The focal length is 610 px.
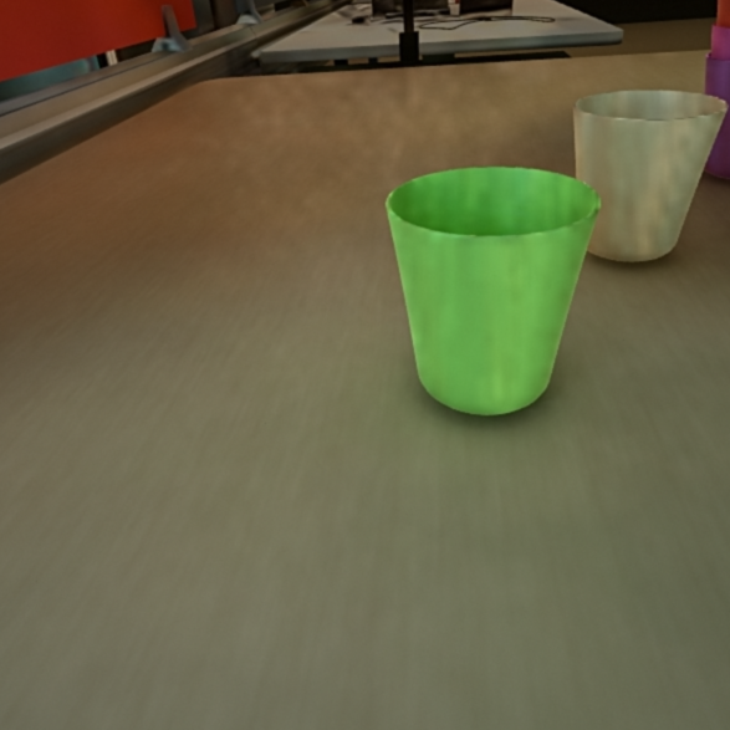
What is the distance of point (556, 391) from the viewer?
0.27 m

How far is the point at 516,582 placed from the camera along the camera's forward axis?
19.1cm

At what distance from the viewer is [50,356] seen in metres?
0.32

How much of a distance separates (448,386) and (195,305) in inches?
6.96

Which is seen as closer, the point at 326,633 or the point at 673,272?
the point at 326,633

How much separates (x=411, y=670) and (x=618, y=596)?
0.214 feet

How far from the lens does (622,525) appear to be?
0.677ft

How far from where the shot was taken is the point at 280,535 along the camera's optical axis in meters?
0.21

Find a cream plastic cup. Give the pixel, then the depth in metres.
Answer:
(636,221), 0.341 metres

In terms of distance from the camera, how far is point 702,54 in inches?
37.45

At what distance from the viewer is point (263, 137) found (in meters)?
0.69

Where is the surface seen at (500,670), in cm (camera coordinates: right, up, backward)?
(3.6, -8.1, -17.0)

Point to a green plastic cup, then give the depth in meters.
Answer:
[478, 249], 0.198 meters

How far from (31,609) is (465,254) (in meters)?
0.18

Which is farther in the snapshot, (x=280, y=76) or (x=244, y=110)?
(x=280, y=76)

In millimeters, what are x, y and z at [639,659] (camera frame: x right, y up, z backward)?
(73, -78, -170)

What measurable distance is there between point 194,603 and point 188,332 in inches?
6.72

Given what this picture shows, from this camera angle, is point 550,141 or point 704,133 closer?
point 704,133

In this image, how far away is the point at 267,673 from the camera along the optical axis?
173 mm
